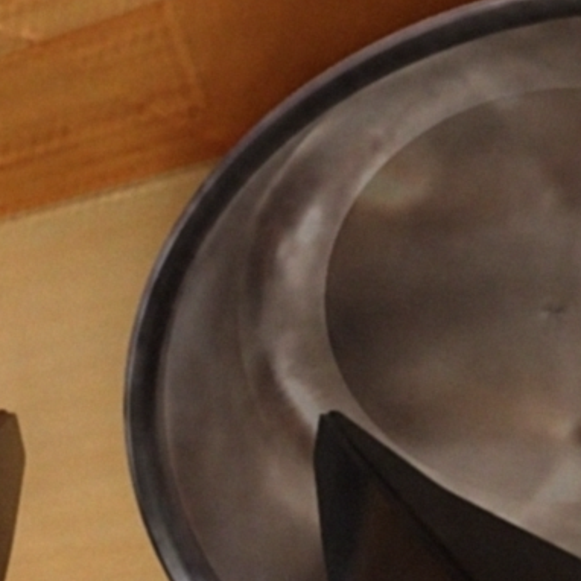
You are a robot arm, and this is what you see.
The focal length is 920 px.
Side offset from my fingertips to the surface at x=435, y=172? Tell me briefly.
Roughly 4 centimetres to the right for the surface at x=435, y=172.

what's the forward distance to the surface at x=435, y=172 from the fingertips along the gripper's pointing direction
Answer in a sentence.
That'd be 4 centimetres.

